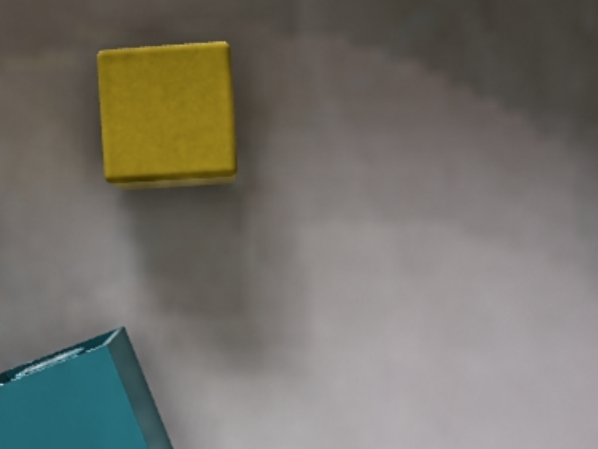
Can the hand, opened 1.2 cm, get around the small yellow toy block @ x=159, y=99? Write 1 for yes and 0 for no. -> 0
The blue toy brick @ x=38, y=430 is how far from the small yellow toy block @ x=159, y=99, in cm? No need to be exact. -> Approximately 7 cm
